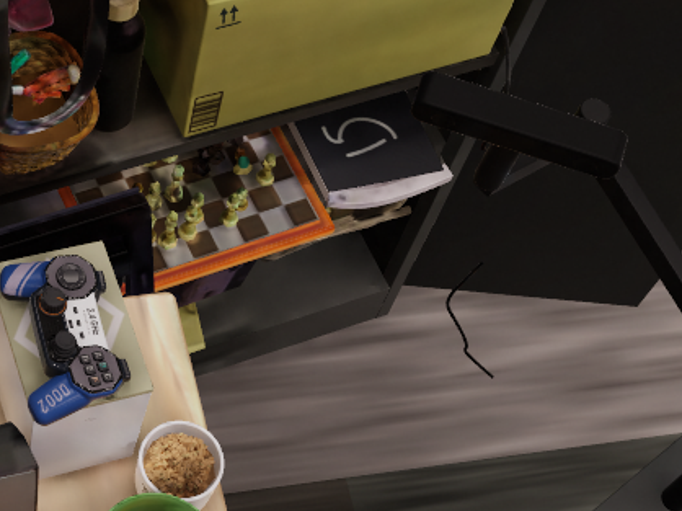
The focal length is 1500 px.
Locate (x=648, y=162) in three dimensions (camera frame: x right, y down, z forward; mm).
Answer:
(468, -139, 2399)

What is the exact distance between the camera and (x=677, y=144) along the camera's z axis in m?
2.361

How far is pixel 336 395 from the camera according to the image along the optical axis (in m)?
2.662

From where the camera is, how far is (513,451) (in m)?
2.683

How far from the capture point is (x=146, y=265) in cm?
190.7

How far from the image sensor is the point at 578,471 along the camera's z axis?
8.832 feet

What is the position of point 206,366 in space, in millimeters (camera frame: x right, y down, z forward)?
(-232, 192, 2589)

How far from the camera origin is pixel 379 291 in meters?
2.650

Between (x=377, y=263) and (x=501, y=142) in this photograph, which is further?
(x=377, y=263)

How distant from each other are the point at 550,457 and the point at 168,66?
1141 millimetres

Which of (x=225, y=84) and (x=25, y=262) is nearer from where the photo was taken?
(x=25, y=262)

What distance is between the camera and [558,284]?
271.0 cm

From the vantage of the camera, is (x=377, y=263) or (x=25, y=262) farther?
(x=377, y=263)

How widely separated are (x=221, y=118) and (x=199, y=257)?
0.288 meters

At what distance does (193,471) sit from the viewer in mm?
1399

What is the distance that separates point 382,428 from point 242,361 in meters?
0.274

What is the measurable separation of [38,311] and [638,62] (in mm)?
1174

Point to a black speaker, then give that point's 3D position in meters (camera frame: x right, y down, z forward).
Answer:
(8, 482), at (-0.281, 0.192, 1.241)
